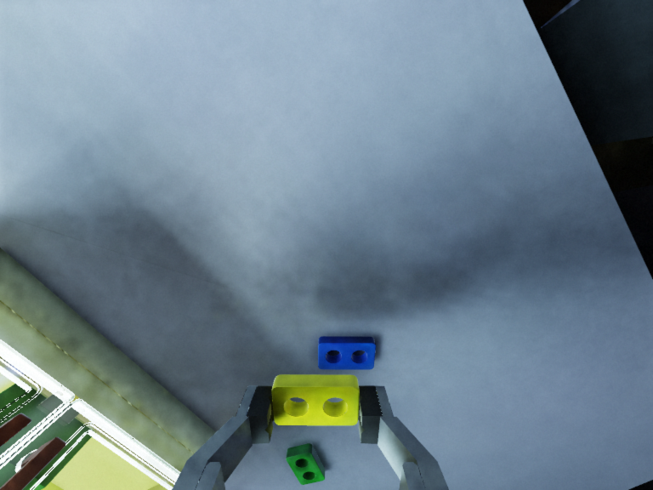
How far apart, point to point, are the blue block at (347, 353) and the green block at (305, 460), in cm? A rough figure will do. It comes to 14 centimetres.
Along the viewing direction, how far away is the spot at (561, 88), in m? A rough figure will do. About 0.12 metres from the camera.
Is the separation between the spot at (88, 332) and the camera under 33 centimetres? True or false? True.
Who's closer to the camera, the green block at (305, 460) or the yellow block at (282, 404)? The yellow block is closer to the camera.
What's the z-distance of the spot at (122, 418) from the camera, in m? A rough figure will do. Roughly 0.15 metres from the viewpoint.
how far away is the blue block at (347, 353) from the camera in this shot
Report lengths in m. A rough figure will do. About 0.16 metres.
